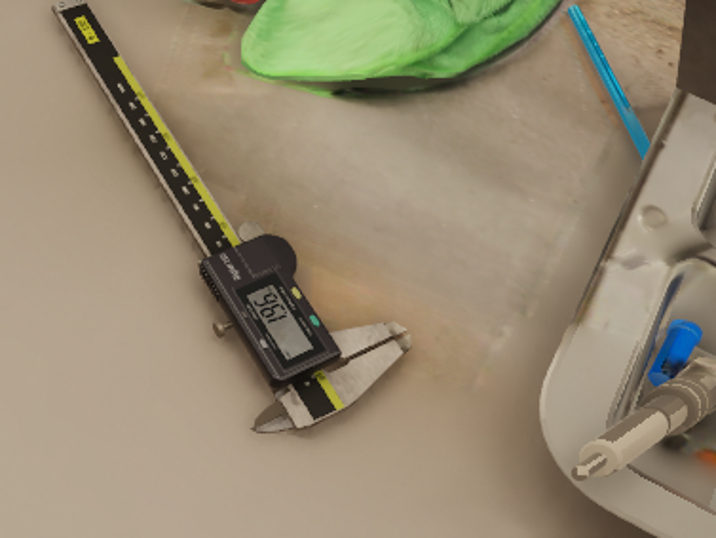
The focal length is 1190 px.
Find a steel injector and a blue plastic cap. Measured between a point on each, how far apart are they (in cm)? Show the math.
Steel injector: at (697, 379), depth ~ 43.0 cm
Blue plastic cap: at (667, 364), depth ~ 45.7 cm
Difference in the image plane ~ 0.2 cm
Depth difference = 45.7 - 43.0 = 2.7 cm
Total distance = sqrt(difference in the image plane**2 + depth difference**2) = sqrt(0.2**2 + 2.7**2) = 2.7 cm
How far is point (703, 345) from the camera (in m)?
0.47
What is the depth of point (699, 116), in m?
0.50
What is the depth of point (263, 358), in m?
0.44
